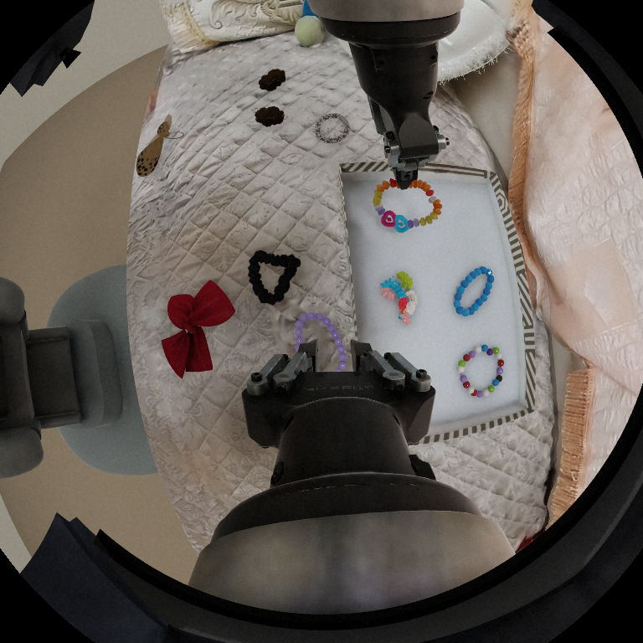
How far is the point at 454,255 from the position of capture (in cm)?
31.6

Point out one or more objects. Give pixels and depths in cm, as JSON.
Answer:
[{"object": "multicolour twisted bracelet", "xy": [405, 310], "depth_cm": 29.8}, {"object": "blue beaded bracelet", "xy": [473, 275], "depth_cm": 30.4}, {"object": "red fabric hair bow", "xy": [189, 344], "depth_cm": 29.7}, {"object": "multicolour heart-link beaded bracelet", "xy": [380, 210], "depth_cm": 27.8}, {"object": "purple beaded bracelet", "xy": [342, 364], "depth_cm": 30.1}, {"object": "dark brown scrunchie", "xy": [275, 78], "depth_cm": 32.4}]

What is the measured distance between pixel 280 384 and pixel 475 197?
382 mm

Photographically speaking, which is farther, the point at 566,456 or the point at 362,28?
the point at 566,456

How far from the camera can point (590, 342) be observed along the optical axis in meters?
0.206

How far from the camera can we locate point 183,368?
0.293 meters

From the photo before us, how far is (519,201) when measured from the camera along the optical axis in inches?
11.73

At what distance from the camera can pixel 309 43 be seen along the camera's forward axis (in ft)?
1.125

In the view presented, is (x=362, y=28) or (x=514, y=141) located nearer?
(x=362, y=28)

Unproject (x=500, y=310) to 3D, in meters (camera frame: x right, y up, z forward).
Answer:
(0.240, 0.015, 0.310)

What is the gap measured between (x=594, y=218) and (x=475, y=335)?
22.9cm

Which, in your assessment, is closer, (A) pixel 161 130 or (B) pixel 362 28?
(B) pixel 362 28

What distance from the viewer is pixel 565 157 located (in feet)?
0.662

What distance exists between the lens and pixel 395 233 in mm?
320

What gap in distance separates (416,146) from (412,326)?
0.708ft

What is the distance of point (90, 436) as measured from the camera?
467 millimetres

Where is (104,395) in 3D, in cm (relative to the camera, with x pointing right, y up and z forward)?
(-44.3, -15.1, 41.4)
